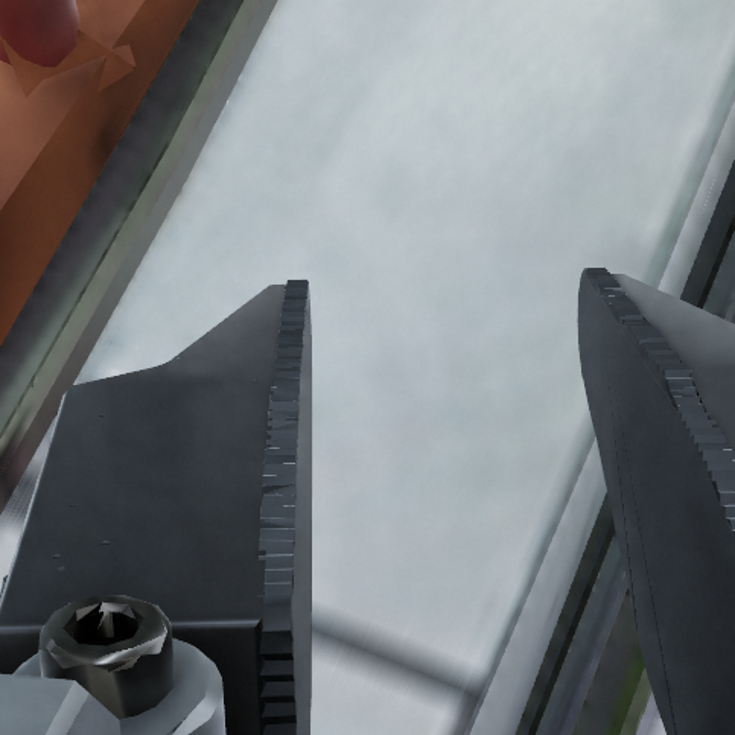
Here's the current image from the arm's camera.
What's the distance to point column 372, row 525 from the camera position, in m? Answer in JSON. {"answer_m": 0.300}
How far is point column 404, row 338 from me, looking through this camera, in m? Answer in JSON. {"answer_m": 0.316}
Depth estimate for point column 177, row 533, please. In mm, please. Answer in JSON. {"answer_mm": 85}
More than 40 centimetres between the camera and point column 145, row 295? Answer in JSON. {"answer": false}
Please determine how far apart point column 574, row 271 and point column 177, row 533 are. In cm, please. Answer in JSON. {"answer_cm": 24.3}
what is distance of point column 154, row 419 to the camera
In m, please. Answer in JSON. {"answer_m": 0.096}
